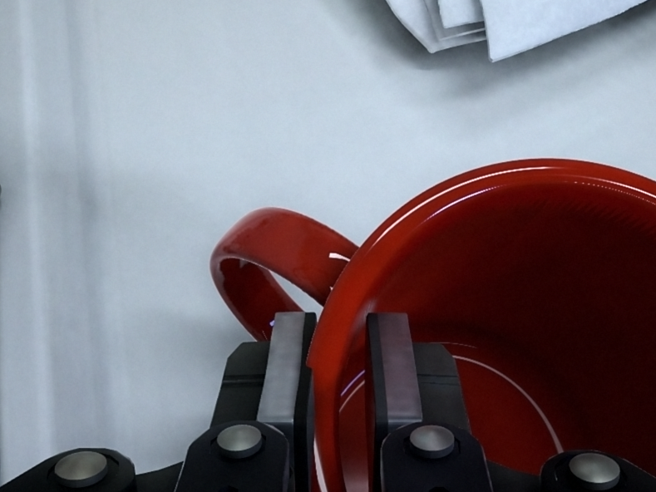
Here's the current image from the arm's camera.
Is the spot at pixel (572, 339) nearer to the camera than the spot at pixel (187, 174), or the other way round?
spot at pixel (572, 339)

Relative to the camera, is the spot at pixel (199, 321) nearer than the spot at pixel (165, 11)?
Yes

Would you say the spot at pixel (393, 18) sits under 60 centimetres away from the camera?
Yes

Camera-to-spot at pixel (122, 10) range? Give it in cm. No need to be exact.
27

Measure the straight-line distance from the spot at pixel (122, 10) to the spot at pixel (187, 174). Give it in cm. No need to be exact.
6

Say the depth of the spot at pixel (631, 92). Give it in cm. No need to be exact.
26

